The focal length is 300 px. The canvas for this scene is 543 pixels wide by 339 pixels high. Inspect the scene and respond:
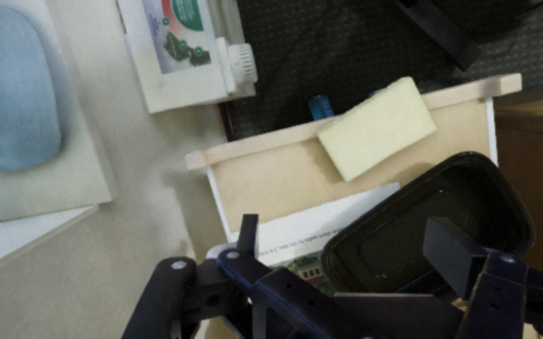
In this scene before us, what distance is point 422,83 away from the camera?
1.004m

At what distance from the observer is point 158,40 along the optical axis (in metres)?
0.432

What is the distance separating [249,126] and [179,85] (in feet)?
2.045

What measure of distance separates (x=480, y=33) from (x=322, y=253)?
1.019 metres

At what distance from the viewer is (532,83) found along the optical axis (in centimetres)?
98.7

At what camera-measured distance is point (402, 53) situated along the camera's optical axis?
38.82 inches

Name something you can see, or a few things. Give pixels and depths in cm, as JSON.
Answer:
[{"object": "yellow sponge", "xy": [392, 129], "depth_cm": 33.2}]

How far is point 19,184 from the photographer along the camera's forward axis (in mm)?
309

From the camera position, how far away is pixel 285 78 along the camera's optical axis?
102.3 centimetres

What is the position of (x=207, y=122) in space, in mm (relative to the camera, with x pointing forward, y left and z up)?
(794, 170, 125)

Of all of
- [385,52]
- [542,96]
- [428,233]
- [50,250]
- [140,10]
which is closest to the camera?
[428,233]

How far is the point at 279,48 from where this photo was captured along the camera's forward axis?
1001mm

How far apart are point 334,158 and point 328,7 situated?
2.665 ft

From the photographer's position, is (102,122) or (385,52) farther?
(385,52)

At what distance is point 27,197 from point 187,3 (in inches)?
12.34

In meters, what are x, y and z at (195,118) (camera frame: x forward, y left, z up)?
(0.702, 0.178, 0.121)

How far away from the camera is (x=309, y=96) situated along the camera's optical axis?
103.2 cm

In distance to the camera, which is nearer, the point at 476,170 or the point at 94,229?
the point at 94,229
